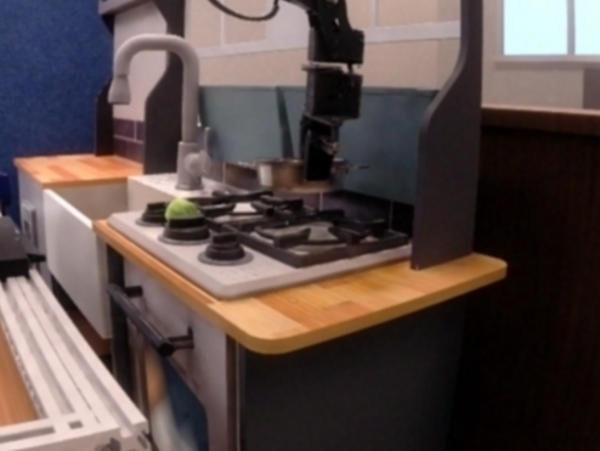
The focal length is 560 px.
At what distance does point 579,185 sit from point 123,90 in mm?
651

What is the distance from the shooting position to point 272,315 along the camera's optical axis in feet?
1.318

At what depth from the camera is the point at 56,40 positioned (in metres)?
1.237

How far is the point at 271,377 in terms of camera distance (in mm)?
427

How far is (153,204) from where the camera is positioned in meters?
0.604

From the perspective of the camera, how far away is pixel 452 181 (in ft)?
1.683

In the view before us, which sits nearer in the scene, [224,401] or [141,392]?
[224,401]

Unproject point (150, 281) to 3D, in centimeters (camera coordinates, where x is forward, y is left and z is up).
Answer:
(57.8, 15.7, -6.1)

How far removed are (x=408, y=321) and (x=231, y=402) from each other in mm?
183

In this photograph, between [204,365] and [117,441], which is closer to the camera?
[117,441]

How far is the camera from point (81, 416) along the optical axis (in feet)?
0.740

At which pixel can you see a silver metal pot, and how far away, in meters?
[267, 178], 0.544 meters

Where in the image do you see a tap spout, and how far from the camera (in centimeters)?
[118,92], 81.0 centimeters

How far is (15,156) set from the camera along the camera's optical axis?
1240mm

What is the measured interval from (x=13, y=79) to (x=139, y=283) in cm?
86.7

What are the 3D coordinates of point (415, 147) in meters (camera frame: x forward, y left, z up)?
(0.539, -0.114, 0.075)

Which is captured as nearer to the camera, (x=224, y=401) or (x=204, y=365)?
(x=224, y=401)

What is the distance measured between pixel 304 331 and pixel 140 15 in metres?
0.943

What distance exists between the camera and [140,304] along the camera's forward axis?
0.626 m
